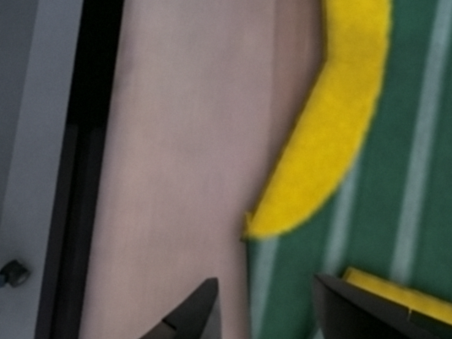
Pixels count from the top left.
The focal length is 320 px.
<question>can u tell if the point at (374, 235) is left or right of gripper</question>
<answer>right</answer>
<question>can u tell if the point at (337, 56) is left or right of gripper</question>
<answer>right</answer>
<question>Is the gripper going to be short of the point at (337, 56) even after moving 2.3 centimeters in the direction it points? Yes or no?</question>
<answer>yes</answer>
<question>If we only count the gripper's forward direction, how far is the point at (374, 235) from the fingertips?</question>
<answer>1.0 inches</answer>
